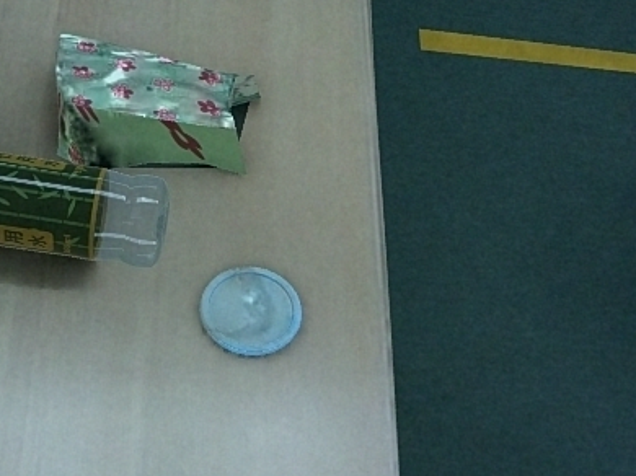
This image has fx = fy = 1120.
depth at the clear water bottle at [111, 215]: 75.0cm
longest side of the shiny floral snack pack: 13.7cm
the shiny floral snack pack - width: 8.7cm
